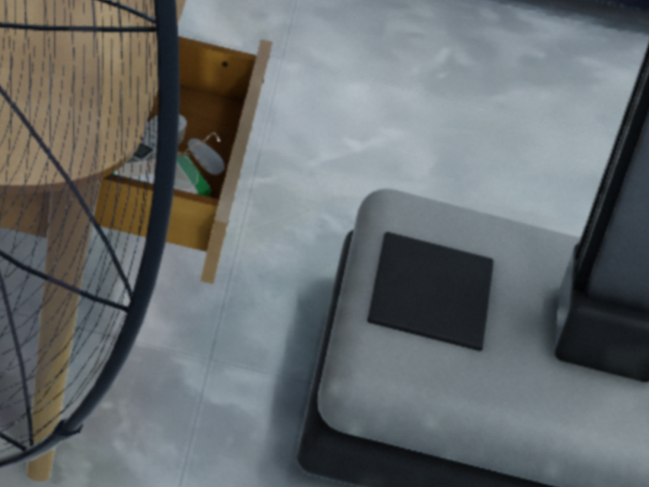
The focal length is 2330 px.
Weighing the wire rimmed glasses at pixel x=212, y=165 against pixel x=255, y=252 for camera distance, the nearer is the wire rimmed glasses at pixel x=212, y=165.
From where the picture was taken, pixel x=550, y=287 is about 306 cm away.
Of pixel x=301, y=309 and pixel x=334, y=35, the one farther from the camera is pixel x=334, y=35.
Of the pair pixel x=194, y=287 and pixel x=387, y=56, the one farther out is pixel x=387, y=56.
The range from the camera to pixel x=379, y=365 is 285 cm.
